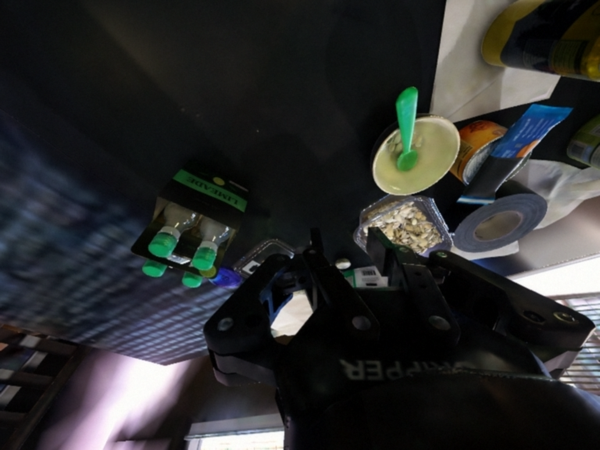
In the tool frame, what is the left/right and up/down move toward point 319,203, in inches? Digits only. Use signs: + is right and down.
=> [0.1, 1.8]
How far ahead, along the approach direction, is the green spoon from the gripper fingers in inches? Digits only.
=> 3.9
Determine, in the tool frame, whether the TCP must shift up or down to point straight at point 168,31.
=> up
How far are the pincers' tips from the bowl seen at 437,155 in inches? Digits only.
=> 9.9
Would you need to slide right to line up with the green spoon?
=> Yes
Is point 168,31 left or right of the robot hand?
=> left
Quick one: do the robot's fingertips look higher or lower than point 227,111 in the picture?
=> Lower
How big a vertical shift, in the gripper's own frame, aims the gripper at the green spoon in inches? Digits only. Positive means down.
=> -4.2
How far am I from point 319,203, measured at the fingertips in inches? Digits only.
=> 10.0
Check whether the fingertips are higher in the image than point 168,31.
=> No
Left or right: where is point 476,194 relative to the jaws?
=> right
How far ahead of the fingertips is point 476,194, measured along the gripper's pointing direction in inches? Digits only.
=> 6.3
